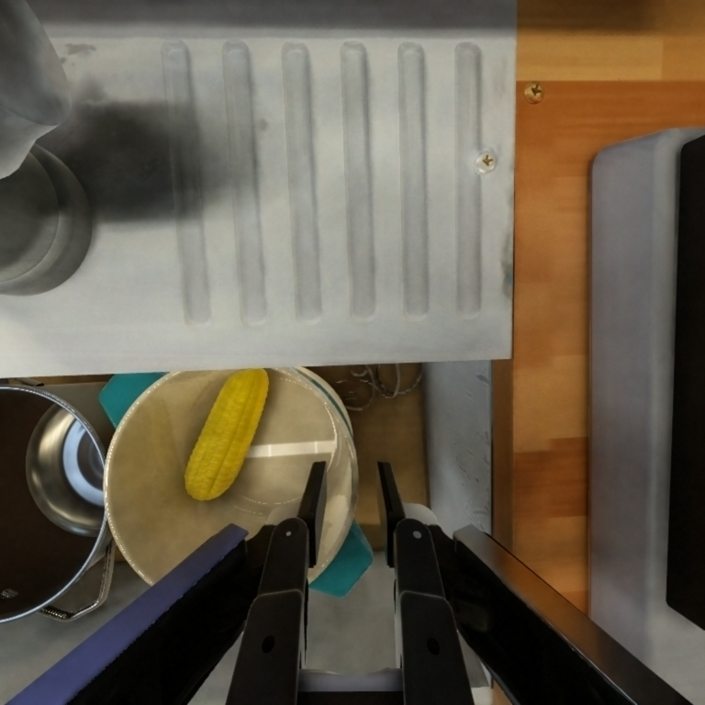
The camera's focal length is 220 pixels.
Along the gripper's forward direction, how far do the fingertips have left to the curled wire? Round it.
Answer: roughly 5 cm
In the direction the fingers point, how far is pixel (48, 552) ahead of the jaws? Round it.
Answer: roughly 2 cm
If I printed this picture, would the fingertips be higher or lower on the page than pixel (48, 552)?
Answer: higher
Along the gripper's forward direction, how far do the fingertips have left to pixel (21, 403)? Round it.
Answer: roughly 3 cm
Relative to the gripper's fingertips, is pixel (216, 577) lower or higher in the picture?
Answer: lower
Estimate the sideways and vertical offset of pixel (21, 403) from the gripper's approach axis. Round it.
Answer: 22 cm left; 3 cm up
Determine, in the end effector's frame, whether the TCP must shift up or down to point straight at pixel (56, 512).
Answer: down
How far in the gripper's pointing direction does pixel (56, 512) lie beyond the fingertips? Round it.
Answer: roughly 4 cm
